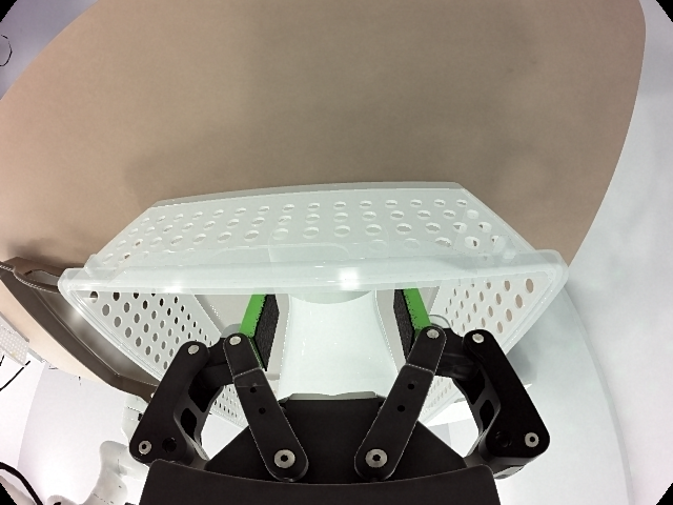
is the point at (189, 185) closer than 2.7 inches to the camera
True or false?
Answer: false
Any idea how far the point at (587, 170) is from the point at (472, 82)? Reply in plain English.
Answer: I get 4.2 inches.
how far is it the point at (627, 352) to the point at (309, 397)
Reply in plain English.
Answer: Straight line: 40.3 inches.
